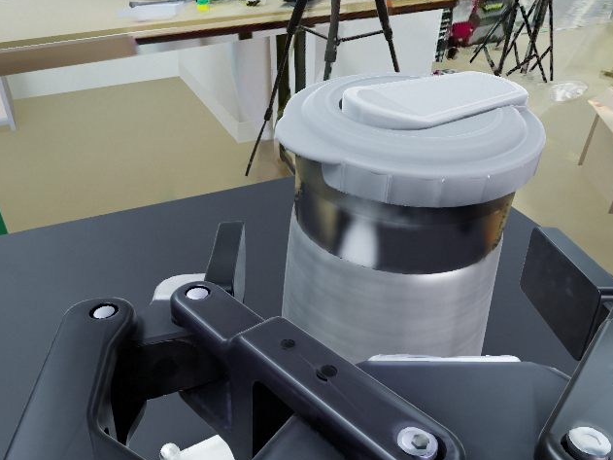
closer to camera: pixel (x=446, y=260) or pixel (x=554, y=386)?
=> pixel (x=554, y=386)
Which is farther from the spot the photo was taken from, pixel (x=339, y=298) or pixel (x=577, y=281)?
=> pixel (x=339, y=298)
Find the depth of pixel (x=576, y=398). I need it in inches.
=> roughly 3.3 inches
